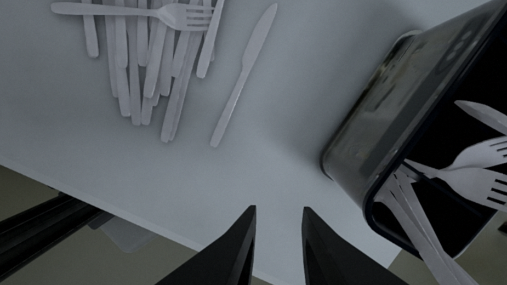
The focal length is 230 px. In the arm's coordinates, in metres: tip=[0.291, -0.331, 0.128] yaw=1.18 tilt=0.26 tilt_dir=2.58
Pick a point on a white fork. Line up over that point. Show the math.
White fork: pixel (478, 157)
Where the gripper would land: (270, 151)
Error right in the picture ≈ 0.140 m
Error up in the picture ≈ 0.023 m (as if seen from straight overhead; perspective puts the point's pixel below the landing spot)
Picture right, in the arm's axes = (cos(yaw), sin(yaw)) = (cos(1.18), sin(1.18)) = (0.381, 0.925)
Picture up, in the arm's axes = (-sin(yaw), cos(yaw)) = (-0.925, 0.381)
Move = error right · picture right + error up · picture up = 0.140 · (0.381, 0.925) + 0.023 · (-0.925, 0.381) = (0.032, 0.138) m
Target = tip + move = (0.291, -0.331) + (0.032, 0.138) = (0.323, -0.193) m
Distance to move = √(0.032² + 0.138²) = 0.142 m
Already lined up (within 0.02 m)? 0.142 ≥ 0.02, so no
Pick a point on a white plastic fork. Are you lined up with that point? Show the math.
White plastic fork: pixel (120, 29)
Where the gripper would land: (270, 151)
Error right in the picture ≈ -0.148 m
Error up in the picture ≈ 0.118 m
Picture right, in the arm's axes = (cos(yaw), sin(yaw)) = (cos(1.18), sin(1.18)) = (0.381, 0.925)
Picture up, in the arm's axes = (-sin(yaw), cos(yaw)) = (-0.925, 0.381)
Move = error right · picture right + error up · picture up = -0.148 · (0.381, 0.925) + 0.118 · (-0.925, 0.381) = (-0.166, -0.092) m
Target = tip + move = (0.291, -0.331) + (-0.166, -0.092) = (0.125, -0.423) m
Distance to move = √((-0.166)² + (-0.092)²) = 0.190 m
Lined up (within 0.02 m)? 0.190 ≥ 0.02, so no
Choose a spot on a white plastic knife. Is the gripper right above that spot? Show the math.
White plastic knife: pixel (261, 31)
Where the gripper would land: (270, 151)
Error right in the picture ≈ -0.012 m
Error up in the picture ≈ 0.127 m
Picture right, in the arm's axes = (cos(yaw), sin(yaw)) = (cos(1.18), sin(1.18)) = (0.381, 0.925)
Picture up, in the arm's axes = (-sin(yaw), cos(yaw)) = (-0.925, 0.381)
Move = error right · picture right + error up · picture up = -0.012 · (0.381, 0.925) + 0.127 · (-0.925, 0.381) = (-0.122, 0.037) m
Target = tip + move = (0.291, -0.331) + (-0.122, 0.037) = (0.169, -0.294) m
Distance to move = √((-0.122)² + 0.037²) = 0.127 m
Lined up (within 0.02 m)? 0.127 ≥ 0.02, so no
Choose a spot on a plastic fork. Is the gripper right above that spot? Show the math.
Plastic fork: pixel (475, 178)
Where the gripper would land: (270, 151)
Error right in the picture ≈ 0.141 m
Error up in the picture ≈ 0.009 m (as if seen from straight overhead; perspective puts the point's pixel below the landing spot)
Picture right, in the arm's axes = (cos(yaw), sin(yaw)) = (cos(1.18), sin(1.18)) = (0.381, 0.925)
Picture up, in the arm's axes = (-sin(yaw), cos(yaw)) = (-0.925, 0.381)
Move = error right · picture right + error up · picture up = 0.141 · (0.381, 0.925) + 0.009 · (-0.925, 0.381) = (0.045, 0.134) m
Target = tip + move = (0.291, -0.331) + (0.045, 0.134) = (0.336, -0.197) m
Distance to move = √(0.045² + 0.134²) = 0.141 m
Lined up (within 0.02 m)? 0.141 ≥ 0.02, so no
